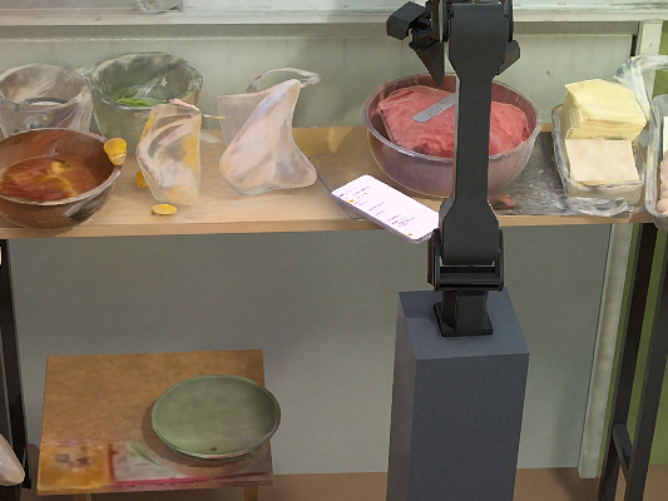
As the crow flies, the spot at 77,216 to the ground meat at pixel 405,103 is 0.48 metres.
Relative to the camera, the phone at pixel 375,198 sits at a depth of 2.34 metres.
From the viewpoint of this photo, the crumpled clear bag at pixel 265,122 is 2.29 metres away.
Judging by eye, the ground meat at pixel 405,103 is 2.38 metres from the camera.
Measured in 3D, the distance from the spot at 494,113 to the crumpled clear bag at pixel 265,122 is 0.34 metres.
The spot at 582,137 appears at a camera distance of 2.41 metres.
